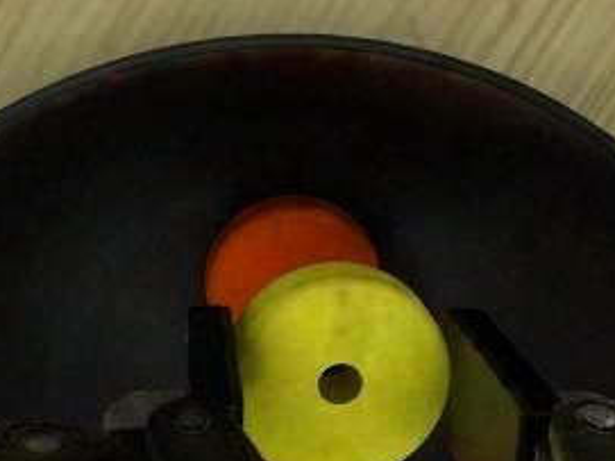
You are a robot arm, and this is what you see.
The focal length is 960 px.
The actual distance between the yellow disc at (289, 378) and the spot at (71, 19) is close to 8.8 centimetres.
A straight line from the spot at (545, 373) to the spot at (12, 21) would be 13.7 centimetres long.
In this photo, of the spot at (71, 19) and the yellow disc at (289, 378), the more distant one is the spot at (71, 19).
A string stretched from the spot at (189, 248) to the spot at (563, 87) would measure 8.9 centimetres.
